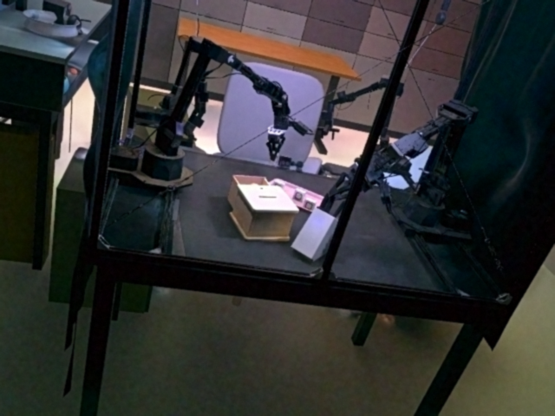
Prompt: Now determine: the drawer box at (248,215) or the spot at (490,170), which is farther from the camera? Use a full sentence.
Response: Out of the drawer box at (248,215) and the spot at (490,170), the one further from the camera is the spot at (490,170).

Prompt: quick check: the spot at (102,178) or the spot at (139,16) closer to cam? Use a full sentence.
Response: In the depth comparison of the spot at (102,178) and the spot at (139,16), the closer one is the spot at (102,178).

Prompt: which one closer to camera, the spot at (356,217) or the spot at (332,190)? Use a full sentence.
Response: Depth-wise, of the spot at (356,217) and the spot at (332,190), the nearer is the spot at (332,190).

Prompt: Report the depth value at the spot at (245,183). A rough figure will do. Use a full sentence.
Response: The distance from the camera to the spot at (245,183) is 6 feet.

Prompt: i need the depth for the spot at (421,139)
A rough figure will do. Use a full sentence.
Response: The range from the camera to the spot at (421,139) is 5 feet.

